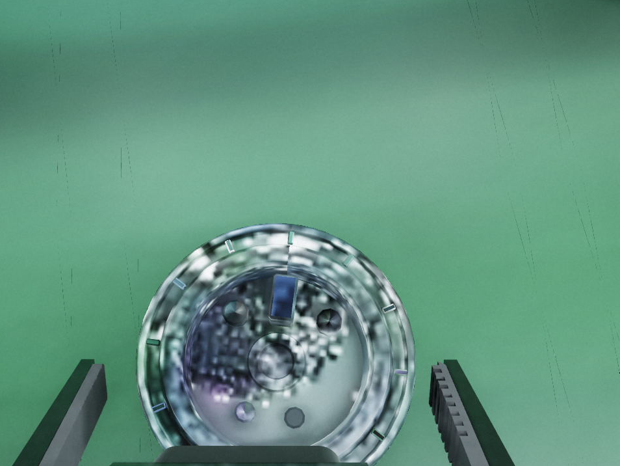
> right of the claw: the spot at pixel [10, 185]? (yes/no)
no
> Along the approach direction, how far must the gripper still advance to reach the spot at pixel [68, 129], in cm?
10.7 cm
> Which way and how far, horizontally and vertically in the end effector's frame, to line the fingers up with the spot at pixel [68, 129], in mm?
left by 82 mm / up by 50 mm
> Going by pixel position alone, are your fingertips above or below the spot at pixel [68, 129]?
below
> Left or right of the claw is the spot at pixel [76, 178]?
left
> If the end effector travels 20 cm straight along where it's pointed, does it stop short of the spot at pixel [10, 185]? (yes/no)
no
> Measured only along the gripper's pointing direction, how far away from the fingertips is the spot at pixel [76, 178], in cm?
9.6 cm
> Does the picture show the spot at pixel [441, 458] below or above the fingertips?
below
